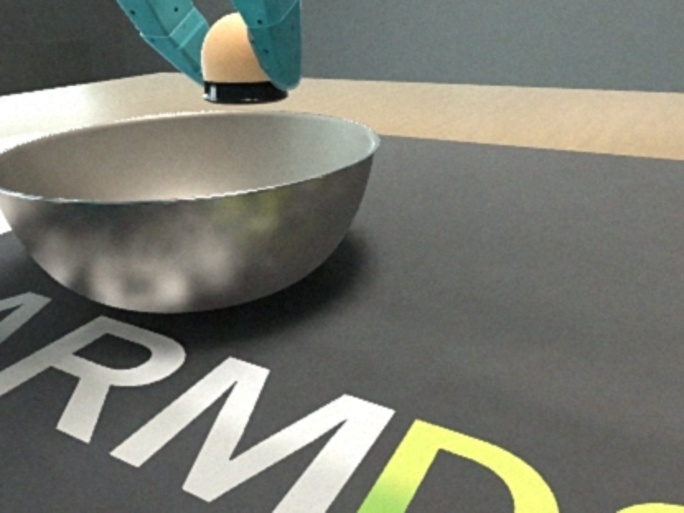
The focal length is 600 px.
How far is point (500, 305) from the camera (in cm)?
17.3
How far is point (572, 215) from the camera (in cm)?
24.2
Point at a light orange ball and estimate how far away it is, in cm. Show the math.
Position in the image: (243, 71)
Edge pixels: (207, 34), (252, 105)
Span in the image = √((252 − 207)² + (105 − 34)²) = 84 px
True span ≈ 2.4 cm
Distance = focal length × true span ÷ span in the image = 600 × 2.4 ÷ 84 = 17.1 cm
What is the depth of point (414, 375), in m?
0.143
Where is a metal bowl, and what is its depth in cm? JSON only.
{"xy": [238, 174], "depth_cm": 25.0}
